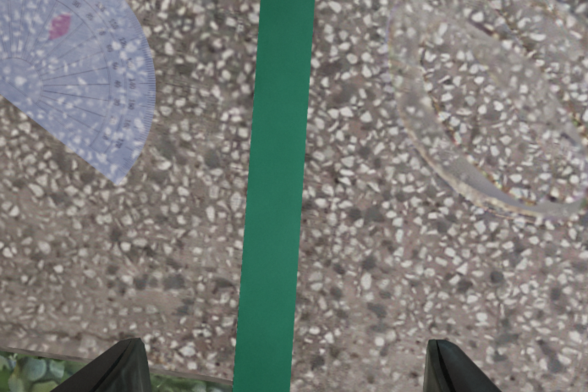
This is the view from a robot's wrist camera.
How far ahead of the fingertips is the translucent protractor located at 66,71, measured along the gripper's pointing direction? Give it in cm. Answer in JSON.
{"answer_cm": 13.8}
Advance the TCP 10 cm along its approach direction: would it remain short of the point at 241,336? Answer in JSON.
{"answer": false}
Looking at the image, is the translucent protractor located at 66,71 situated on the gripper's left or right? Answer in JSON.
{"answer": "left"}
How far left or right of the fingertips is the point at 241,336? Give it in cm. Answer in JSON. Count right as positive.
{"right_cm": -1.6}
